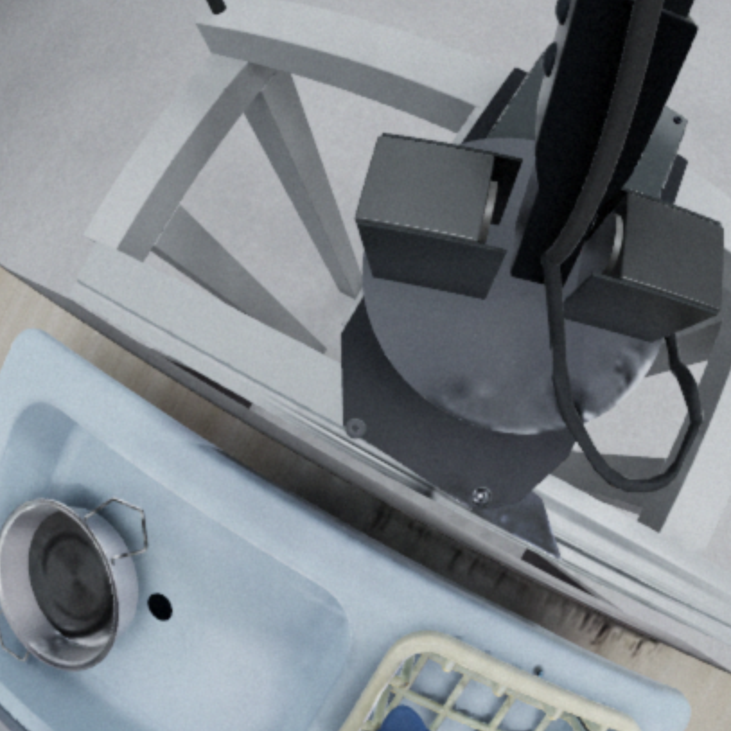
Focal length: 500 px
Could you tell me how far apart the yellow dish rack located at (591, 717) and the metal pot located at (67, 616) really are in centimetres? Answer in a sentence.
=> As the crow flies, the yellow dish rack located at (591, 717) to the metal pot located at (67, 616) is 29 centimeters.
Is it the yellow dish rack located at (591, 717) or the spot at (370, 191) that's farther from the camera? Answer in a sentence.
=> For the yellow dish rack located at (591, 717) versus the spot at (370, 191), the deeper object is the yellow dish rack located at (591, 717).
Say the depth of the metal pot located at (67, 616). Report lengths in centimetres. Answer in a sentence.
=> The image puts the metal pot located at (67, 616) at a depth of 24 centimeters.
